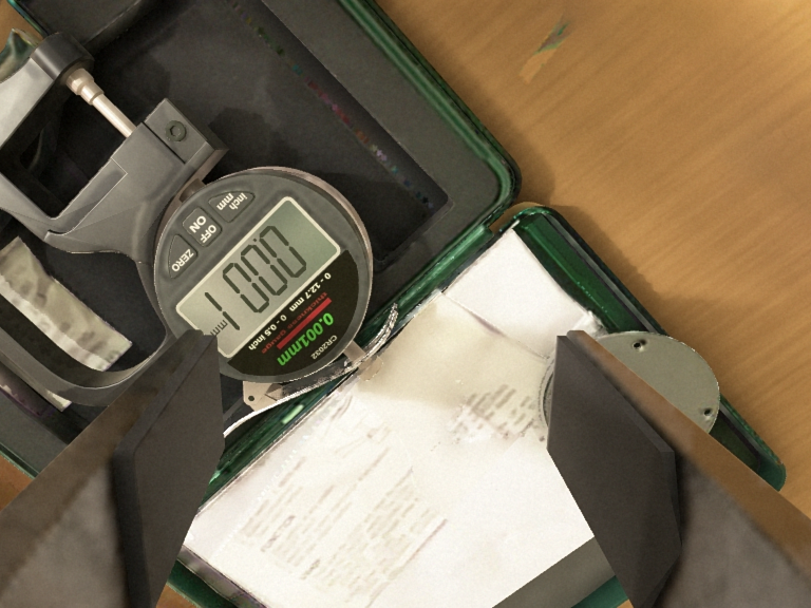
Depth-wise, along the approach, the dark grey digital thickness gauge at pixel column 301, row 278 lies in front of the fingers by 0.022 m.
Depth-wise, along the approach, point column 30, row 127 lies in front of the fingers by 0.039 m.
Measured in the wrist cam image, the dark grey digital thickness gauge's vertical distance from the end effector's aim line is 0.021 m up.
